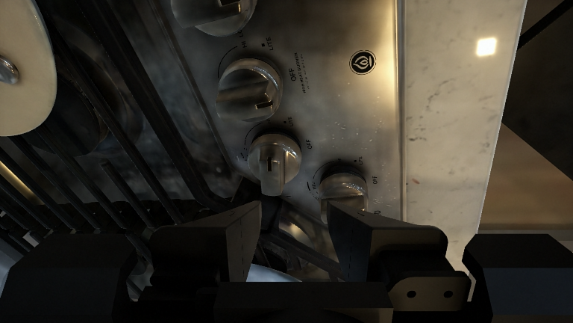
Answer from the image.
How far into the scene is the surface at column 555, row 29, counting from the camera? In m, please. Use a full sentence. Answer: Relative to the camera, the surface at column 555, row 29 sits at a depth of 0.334 m.
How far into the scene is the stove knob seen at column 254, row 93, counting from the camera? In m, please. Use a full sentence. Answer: Relative to the camera, the stove knob seen at column 254, row 93 sits at a depth of 0.201 m.
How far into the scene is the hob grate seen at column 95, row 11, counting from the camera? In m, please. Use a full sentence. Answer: Relative to the camera, the hob grate seen at column 95, row 11 sits at a depth of 0.188 m.
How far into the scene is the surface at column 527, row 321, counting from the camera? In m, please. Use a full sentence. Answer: Relative to the camera, the surface at column 527, row 321 sits at a depth of 0.094 m.
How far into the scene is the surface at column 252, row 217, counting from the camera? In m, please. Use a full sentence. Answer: Relative to the camera, the surface at column 252, row 217 sits at a depth of 0.163 m.
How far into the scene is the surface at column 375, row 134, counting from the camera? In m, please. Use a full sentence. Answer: Relative to the camera, the surface at column 375, row 134 sits at a depth of 0.256 m.
